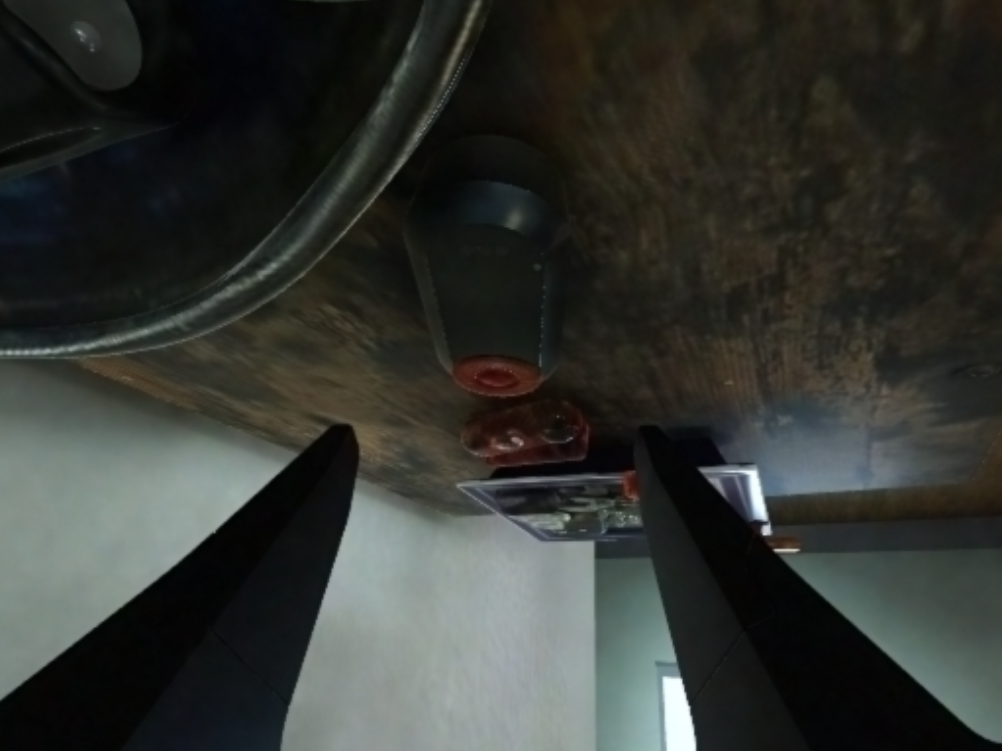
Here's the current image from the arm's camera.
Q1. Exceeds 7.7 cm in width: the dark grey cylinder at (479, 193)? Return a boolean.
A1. false

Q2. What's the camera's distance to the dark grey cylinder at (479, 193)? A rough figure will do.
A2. 12 cm

